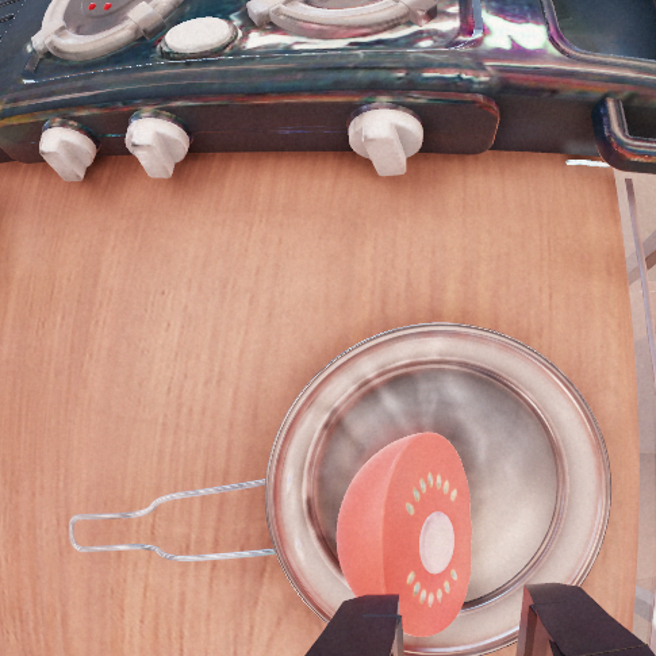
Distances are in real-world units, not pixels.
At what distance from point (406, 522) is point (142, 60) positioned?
0.620 ft

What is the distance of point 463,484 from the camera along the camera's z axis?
14.9 centimetres

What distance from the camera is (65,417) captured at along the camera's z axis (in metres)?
0.190

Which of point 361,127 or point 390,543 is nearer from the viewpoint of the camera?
point 390,543

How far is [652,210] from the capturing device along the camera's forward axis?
0.874m

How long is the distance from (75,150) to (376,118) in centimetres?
13.0

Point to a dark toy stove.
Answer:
(202,7)

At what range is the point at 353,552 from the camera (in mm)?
123

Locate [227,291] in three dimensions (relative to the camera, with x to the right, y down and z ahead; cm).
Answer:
(-3.8, -1.3, 19.1)

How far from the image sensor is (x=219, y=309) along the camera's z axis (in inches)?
7.47

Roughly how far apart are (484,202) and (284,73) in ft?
0.291

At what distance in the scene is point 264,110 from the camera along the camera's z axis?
0.169 meters

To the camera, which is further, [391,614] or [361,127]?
[361,127]

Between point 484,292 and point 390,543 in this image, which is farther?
point 484,292

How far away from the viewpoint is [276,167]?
0.201m

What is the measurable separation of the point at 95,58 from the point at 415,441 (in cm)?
19.5

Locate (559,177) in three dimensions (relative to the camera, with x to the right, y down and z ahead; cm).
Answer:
(9.1, -5.9, 18.0)

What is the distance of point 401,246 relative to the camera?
0.604 ft
